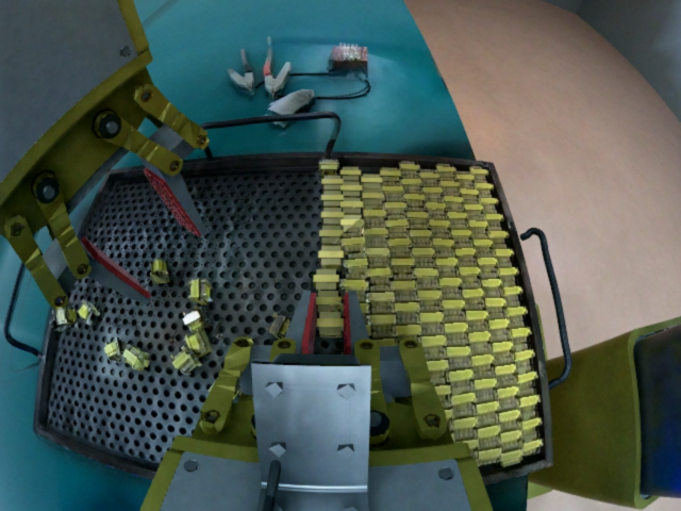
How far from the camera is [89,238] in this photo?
24.3 cm

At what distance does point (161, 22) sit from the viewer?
1.693 feet

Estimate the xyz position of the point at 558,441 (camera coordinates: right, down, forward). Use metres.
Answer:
(0.203, 0.173, 0.207)

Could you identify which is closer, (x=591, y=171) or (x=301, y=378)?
(x=301, y=378)

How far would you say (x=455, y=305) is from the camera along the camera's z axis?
207 mm

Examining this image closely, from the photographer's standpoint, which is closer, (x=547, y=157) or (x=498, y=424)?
(x=498, y=424)

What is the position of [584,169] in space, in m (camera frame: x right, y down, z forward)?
(1.339, -0.470, 1.313)

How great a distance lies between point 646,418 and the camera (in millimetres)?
121

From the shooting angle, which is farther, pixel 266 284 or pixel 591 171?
pixel 591 171

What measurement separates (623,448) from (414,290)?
8.21 inches

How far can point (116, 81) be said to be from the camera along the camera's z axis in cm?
8.1

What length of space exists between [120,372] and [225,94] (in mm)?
336

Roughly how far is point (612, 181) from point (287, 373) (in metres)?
2.046

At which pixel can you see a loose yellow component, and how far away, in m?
[197,285], 0.208 m

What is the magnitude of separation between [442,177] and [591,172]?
170.9 cm

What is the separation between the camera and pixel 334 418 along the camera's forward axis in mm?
65

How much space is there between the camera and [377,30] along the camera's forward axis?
434 mm

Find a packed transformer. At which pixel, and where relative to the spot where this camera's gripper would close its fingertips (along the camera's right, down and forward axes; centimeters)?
(405, 309), offset (5.1, 0.2, 1.0)

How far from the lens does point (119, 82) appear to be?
83 mm
